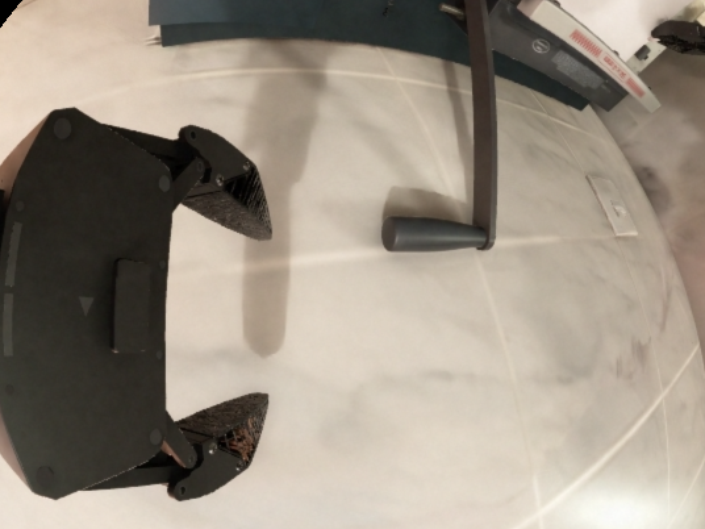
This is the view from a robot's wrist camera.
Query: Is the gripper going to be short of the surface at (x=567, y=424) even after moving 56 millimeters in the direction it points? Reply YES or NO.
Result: YES.
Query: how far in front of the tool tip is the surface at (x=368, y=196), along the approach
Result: About 6.9 centimeters.
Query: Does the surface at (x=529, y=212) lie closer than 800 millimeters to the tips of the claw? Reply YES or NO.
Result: YES.
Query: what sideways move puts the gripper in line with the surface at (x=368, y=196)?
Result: Right 5.2 centimeters.
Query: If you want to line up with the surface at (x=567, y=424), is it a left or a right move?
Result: Right.
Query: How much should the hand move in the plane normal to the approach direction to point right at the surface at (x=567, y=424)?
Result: Right 25.0 centimeters; down 11.2 centimeters.
